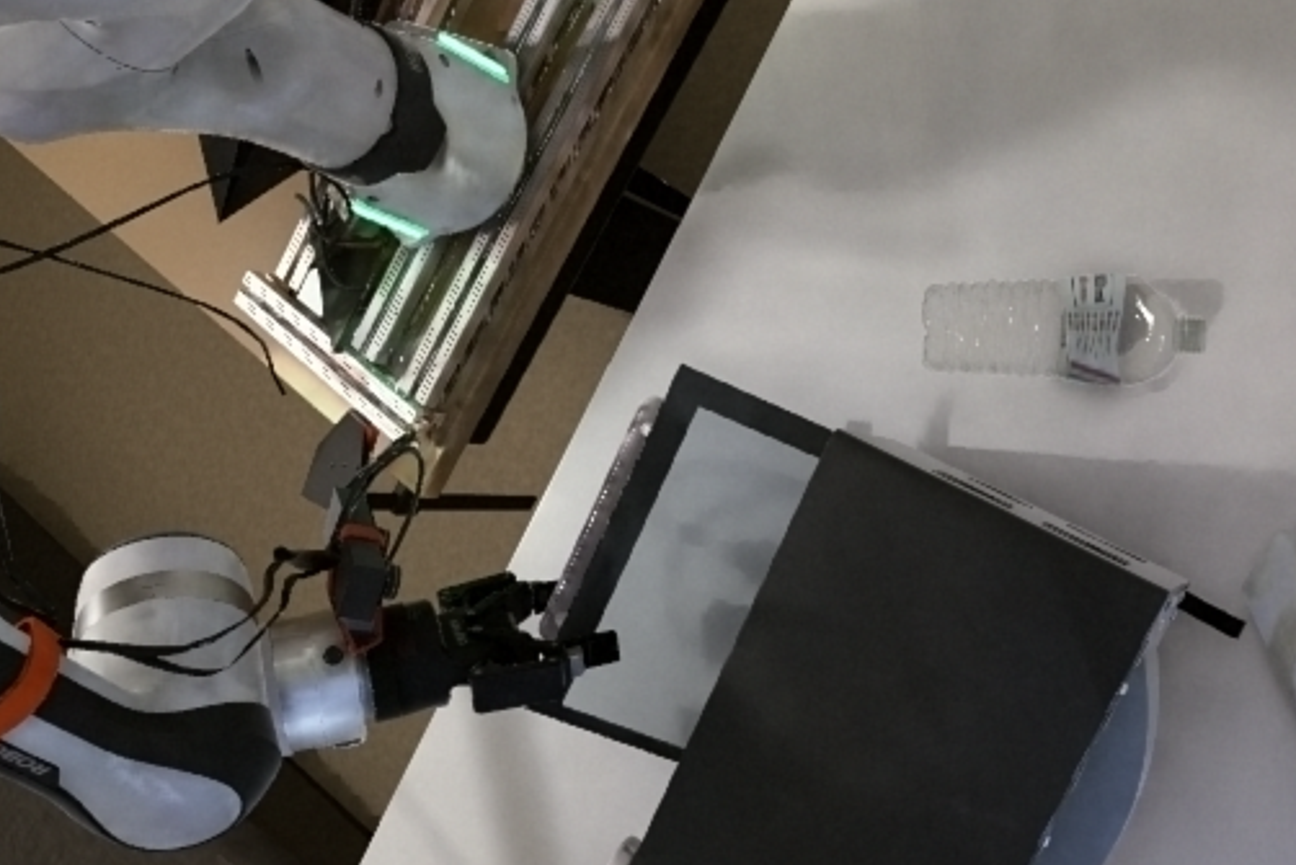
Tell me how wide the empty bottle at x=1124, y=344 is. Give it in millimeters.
roughly 71 mm

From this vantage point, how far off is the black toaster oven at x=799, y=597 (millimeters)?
roughly 658 mm

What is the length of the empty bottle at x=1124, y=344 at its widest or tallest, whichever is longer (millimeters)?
roughly 184 mm

